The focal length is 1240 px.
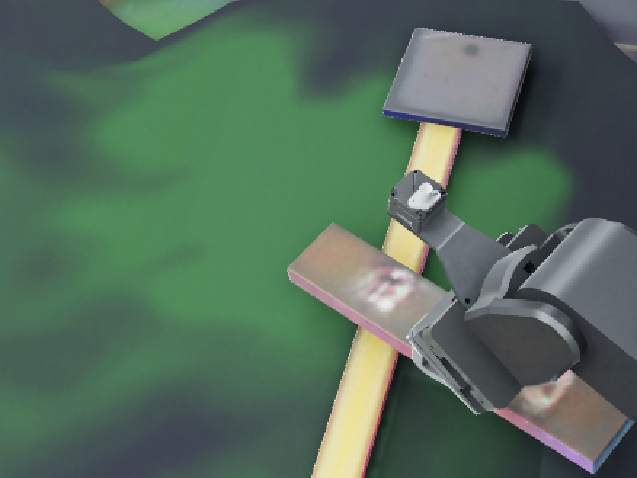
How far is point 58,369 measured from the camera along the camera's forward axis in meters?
0.885

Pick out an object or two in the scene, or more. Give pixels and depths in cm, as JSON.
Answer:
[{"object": "long brown block", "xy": [342, 265], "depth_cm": 86.2}, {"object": "grey square block", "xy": [450, 90], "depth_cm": 98.4}]

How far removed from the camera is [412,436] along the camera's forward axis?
0.824 meters

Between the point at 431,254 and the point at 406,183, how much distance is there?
20.3 cm

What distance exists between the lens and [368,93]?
1014mm

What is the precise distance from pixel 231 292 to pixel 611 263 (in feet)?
1.152

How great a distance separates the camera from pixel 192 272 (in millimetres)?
924

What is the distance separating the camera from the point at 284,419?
0.842m

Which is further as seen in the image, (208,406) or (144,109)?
(144,109)

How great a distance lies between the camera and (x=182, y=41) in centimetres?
107.1

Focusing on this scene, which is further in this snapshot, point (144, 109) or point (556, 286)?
point (144, 109)

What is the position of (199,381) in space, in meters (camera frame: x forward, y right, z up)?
(0.867, -0.082, -0.099)

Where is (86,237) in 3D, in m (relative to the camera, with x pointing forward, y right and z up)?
(0.953, -0.176, 0.001)

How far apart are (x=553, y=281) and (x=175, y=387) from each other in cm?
33.2

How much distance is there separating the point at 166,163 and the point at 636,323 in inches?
18.79

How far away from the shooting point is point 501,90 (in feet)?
3.209

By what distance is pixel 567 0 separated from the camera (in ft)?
3.467

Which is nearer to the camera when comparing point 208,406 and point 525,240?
point 525,240
